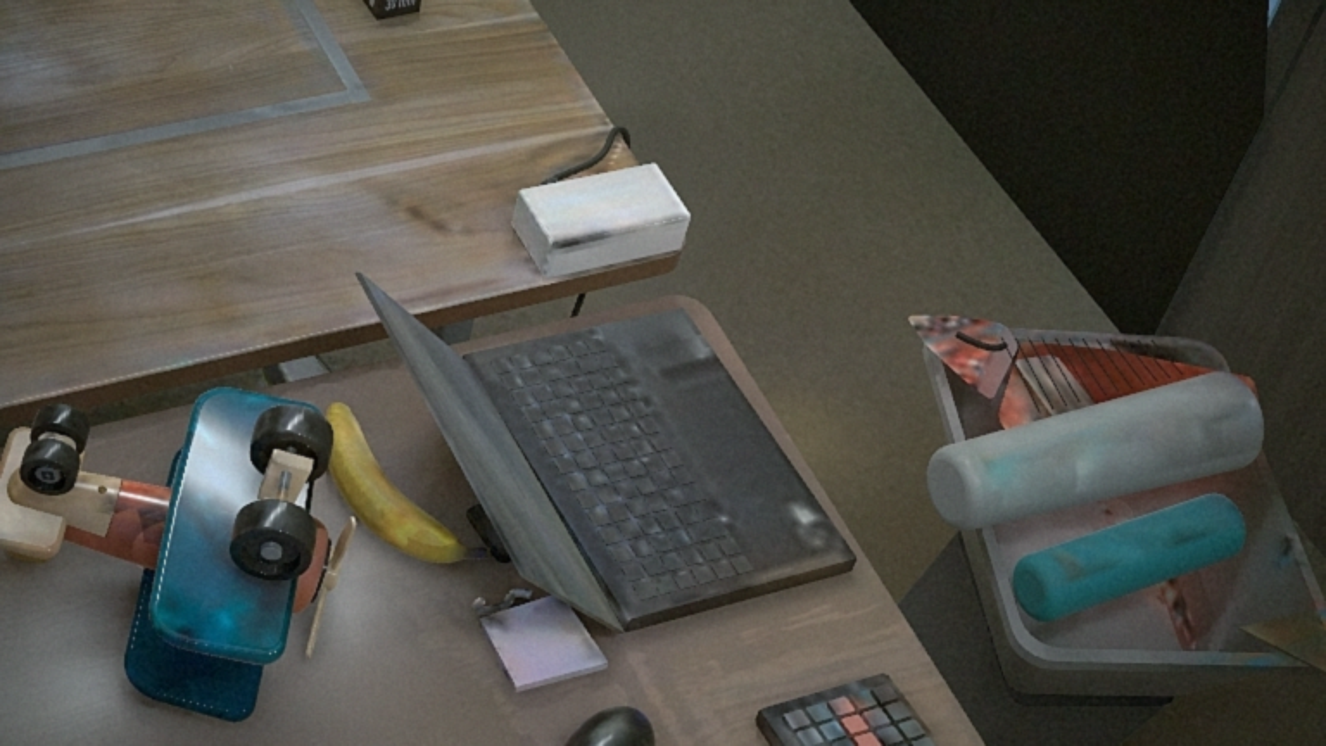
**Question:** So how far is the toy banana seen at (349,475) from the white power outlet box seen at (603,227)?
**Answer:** around 34 cm

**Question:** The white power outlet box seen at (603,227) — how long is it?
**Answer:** around 15 cm

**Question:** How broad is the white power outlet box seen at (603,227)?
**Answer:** around 8 cm

